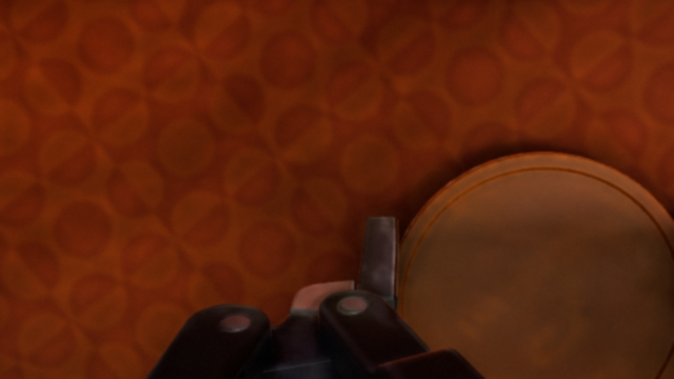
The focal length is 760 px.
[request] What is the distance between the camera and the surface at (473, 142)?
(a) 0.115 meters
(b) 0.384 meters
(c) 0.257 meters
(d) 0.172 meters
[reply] d
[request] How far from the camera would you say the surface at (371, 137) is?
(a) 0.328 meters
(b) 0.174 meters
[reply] b
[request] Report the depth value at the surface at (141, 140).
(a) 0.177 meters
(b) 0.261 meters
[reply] a
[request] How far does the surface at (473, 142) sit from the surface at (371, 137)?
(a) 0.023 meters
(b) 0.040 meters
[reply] a
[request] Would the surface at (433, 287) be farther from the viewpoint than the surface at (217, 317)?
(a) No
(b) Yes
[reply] b
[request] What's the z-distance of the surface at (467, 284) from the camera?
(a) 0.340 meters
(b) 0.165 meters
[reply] b
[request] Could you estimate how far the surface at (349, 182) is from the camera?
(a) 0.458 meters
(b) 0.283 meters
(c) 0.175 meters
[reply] c
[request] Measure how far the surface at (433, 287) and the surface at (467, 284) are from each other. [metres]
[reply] 0.007 meters
